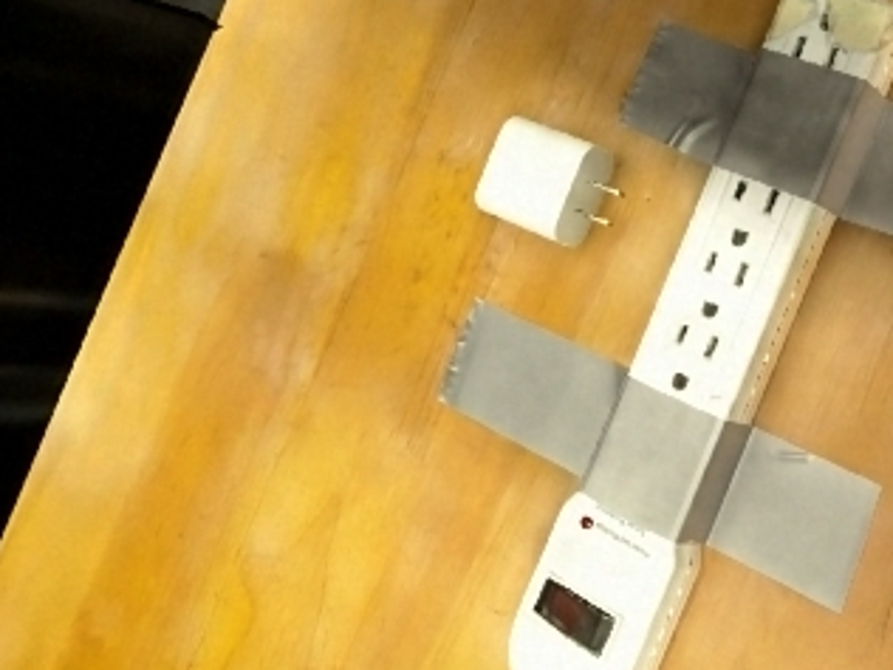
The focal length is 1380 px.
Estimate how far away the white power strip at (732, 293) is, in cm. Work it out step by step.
Physical size ≈ 8.4 cm
Opposite edges: (687, 403), (775, 189)
Size in pixels = √((775 − 687)² + (403 − 189)²) = 231 px
Depth = focal length × physical size / size in pixels = 1380 × 8.4 / 231 = 50.2 cm
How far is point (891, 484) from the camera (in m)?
0.479
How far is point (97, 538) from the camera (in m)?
0.683
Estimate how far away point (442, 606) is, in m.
0.567
